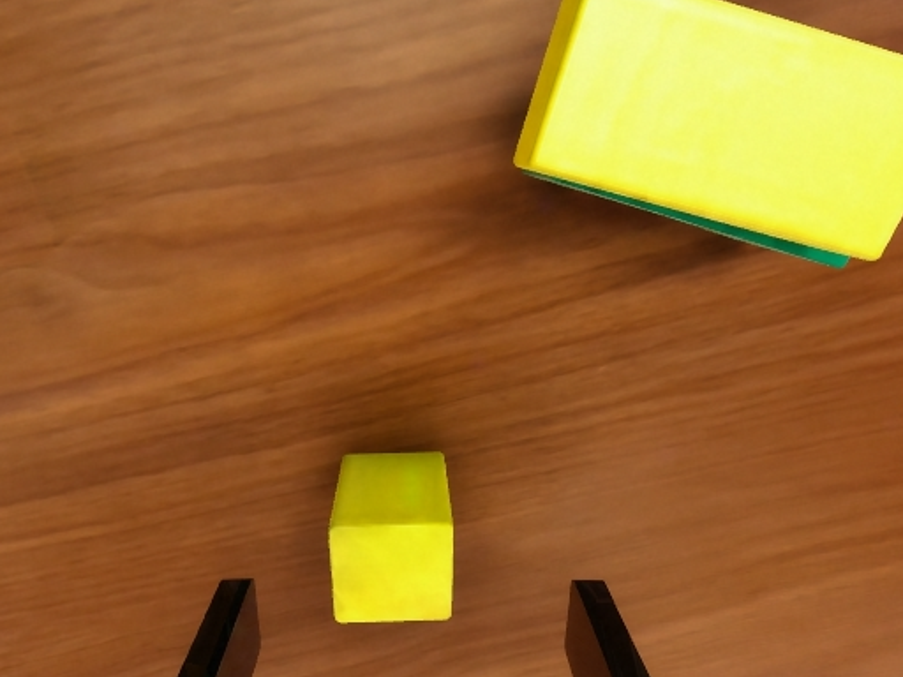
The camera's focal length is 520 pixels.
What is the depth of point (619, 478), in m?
0.150
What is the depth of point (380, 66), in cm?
11.7
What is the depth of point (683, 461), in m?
0.149
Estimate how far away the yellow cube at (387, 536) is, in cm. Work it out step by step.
True size ≈ 2.8 cm
Opposite edges: (329, 538), (452, 535)
Size in pixels = √((452 − 329)² + (538 − 535)²) = 123 px
Distance from the camera = focal length × true size ÷ size in pixels = 520 × 2.8 ÷ 123 = 11.8 cm
